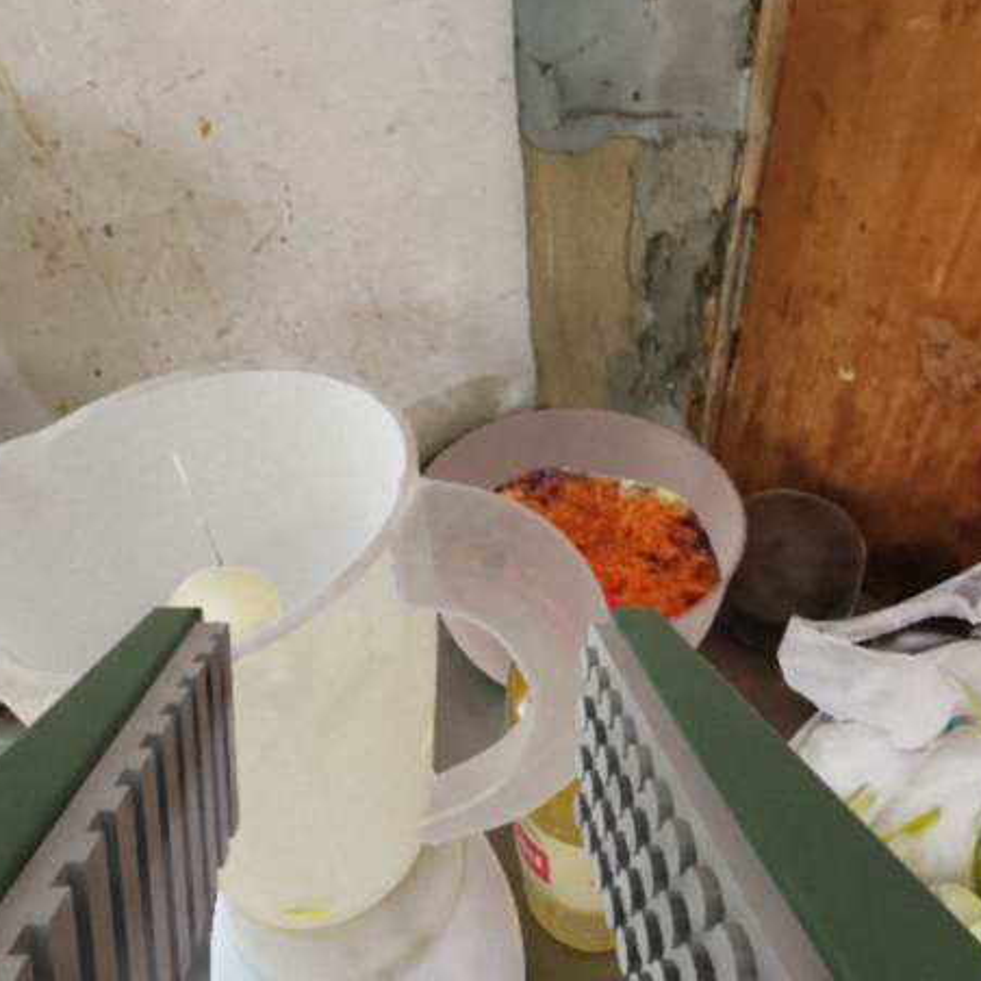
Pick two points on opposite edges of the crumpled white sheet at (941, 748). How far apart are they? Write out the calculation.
Real span ~ 15.1 cm
Opposite edges: (900, 603), (972, 859)
Apparent span = sqrt((972 - 900)**2 + (859 - 603)**2) = 266 px
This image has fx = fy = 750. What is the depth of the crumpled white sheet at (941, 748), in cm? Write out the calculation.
Depth = focal length * real span / apparent span = 750 * 15.1 / 266 = 42.6 cm
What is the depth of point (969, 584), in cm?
46.5
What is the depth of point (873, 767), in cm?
42.2
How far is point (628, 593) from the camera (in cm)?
57.9
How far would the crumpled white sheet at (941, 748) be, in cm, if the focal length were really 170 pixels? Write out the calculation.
Depth = focal length * real span / apparent span = 170 * 15.1 / 266 = 9.7 cm
